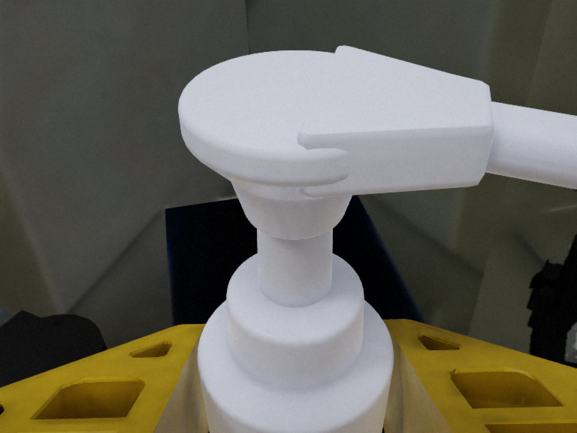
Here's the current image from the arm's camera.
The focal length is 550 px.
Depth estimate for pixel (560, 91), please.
10.8 cm

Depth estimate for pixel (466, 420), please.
6.1 cm

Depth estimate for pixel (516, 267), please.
13.4 cm

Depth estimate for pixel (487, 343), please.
8.1 cm

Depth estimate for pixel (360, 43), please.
22.5 cm

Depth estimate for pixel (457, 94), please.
5.4 cm

